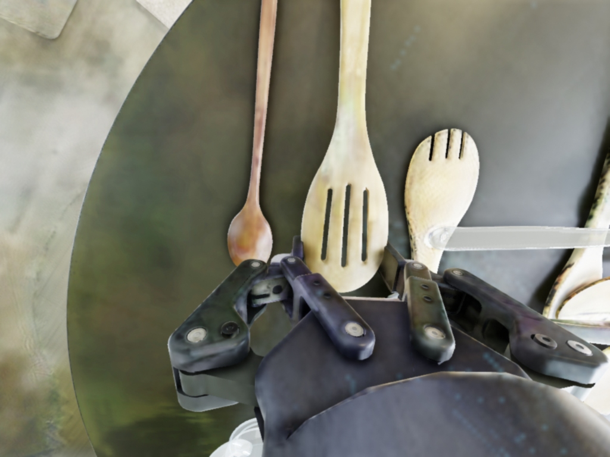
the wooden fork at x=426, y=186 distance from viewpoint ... 19 cm
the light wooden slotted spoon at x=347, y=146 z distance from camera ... 15 cm
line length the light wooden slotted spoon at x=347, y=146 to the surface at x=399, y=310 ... 11 cm
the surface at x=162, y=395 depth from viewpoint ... 25 cm
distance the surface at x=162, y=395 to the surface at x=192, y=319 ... 27 cm
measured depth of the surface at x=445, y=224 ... 20 cm
